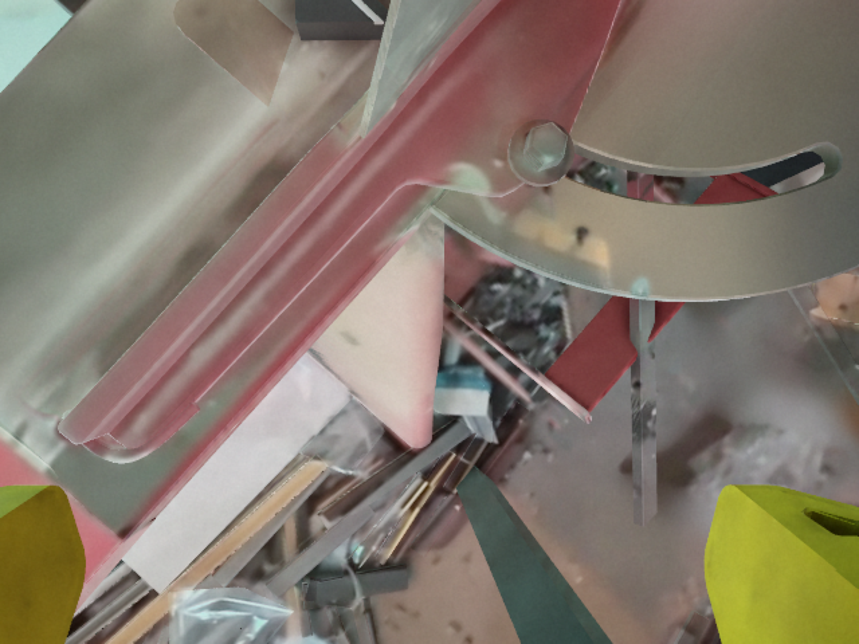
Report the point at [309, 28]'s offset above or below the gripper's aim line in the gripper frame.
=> 14 mm up
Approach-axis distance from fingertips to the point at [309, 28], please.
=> 238 mm
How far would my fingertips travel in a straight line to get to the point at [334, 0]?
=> 241 mm
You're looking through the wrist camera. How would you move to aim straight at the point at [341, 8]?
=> 28 mm left, then 22 mm up
